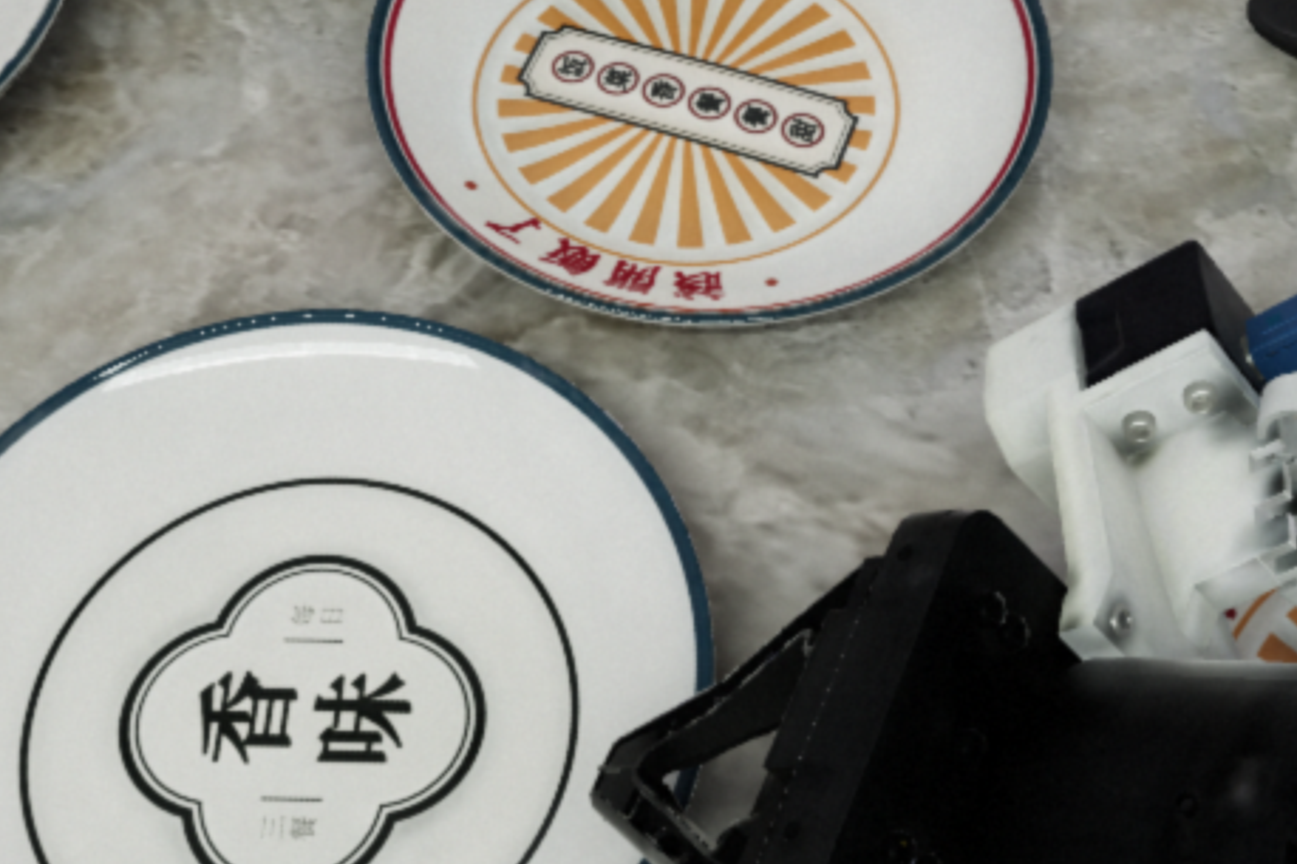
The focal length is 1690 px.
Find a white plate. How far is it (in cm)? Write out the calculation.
Location: (802, 143)
Edges: (366, 79), (1052, 79)
Size in pixels = 1052 - 366 = 686 px
True size ≈ 17.8 cm
Depth = focal length * true size / size in pixels = 1690 * 17.8 / 686 = 43.9 cm
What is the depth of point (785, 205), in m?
0.43
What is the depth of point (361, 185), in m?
0.44
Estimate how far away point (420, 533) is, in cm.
38.2
